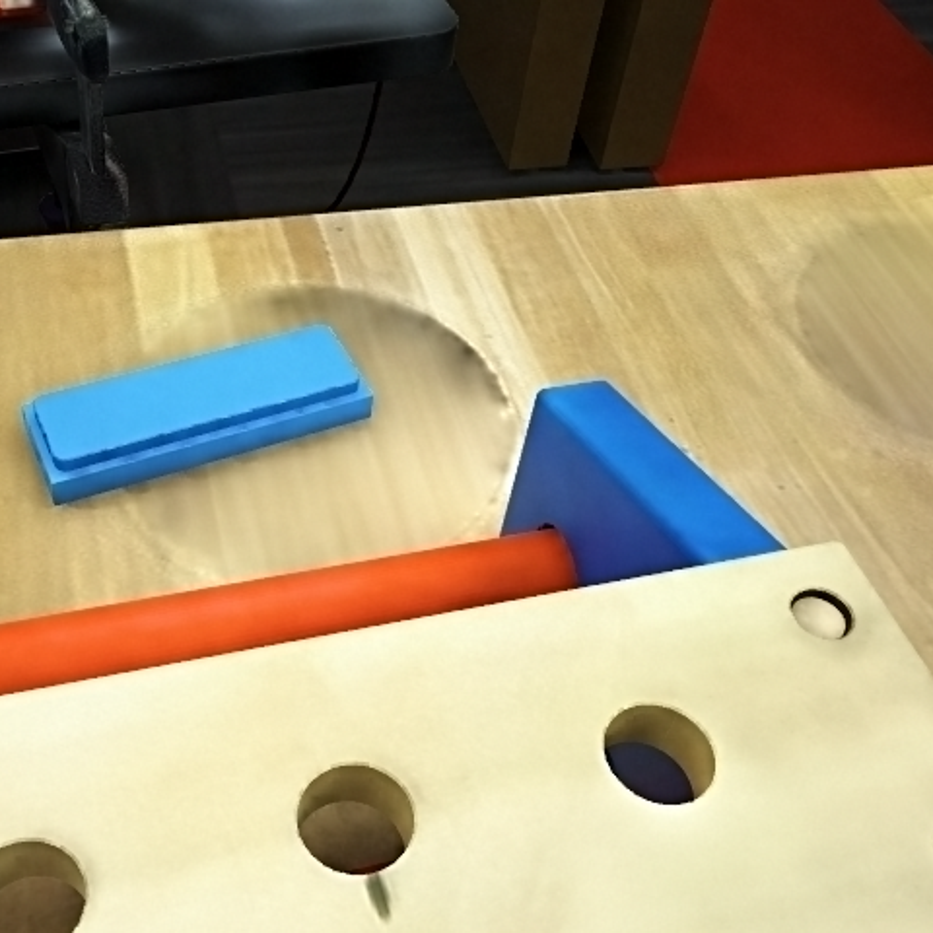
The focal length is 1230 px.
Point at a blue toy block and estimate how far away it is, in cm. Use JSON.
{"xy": [317, 393], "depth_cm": 35.1}
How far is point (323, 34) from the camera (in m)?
0.495
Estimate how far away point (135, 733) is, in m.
0.156
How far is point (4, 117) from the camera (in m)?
0.467
